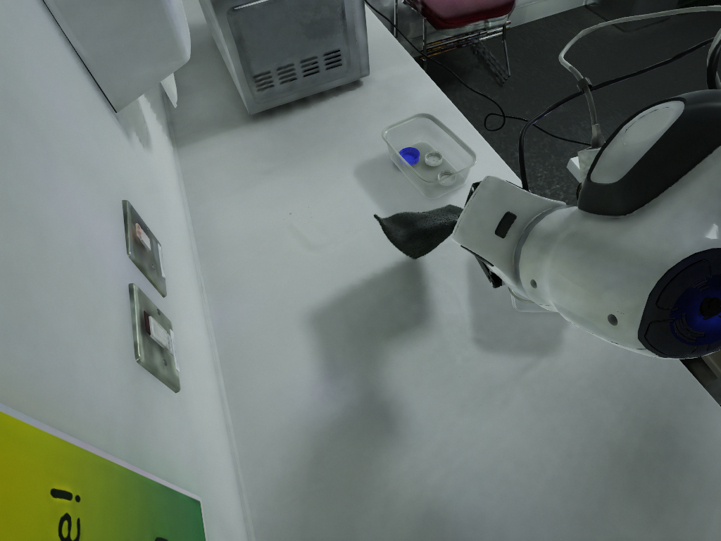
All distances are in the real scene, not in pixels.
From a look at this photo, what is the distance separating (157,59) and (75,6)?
10.0 centimetres

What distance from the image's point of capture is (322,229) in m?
0.784

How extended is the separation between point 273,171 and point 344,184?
0.148m

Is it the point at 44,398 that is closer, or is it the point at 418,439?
the point at 44,398

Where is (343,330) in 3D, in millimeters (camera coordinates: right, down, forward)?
(-24, 87, 667)

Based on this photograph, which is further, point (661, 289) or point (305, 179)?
point (305, 179)

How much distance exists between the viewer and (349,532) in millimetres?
515

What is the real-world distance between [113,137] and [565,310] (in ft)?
1.779

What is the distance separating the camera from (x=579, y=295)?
29.6 centimetres

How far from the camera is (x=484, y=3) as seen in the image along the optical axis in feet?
6.724

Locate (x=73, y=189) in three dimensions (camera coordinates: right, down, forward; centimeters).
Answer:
(-24.4, -6.9, 39.0)

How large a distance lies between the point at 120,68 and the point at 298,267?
1.183 ft

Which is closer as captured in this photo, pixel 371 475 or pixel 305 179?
pixel 371 475

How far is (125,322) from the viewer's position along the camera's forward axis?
39.7 centimetres

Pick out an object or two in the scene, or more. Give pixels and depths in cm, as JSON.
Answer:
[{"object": "clear container", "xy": [454, 155], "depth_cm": 82.8}]

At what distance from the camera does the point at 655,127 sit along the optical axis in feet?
0.974

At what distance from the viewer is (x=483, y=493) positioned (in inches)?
20.63

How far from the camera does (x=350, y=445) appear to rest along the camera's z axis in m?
0.570
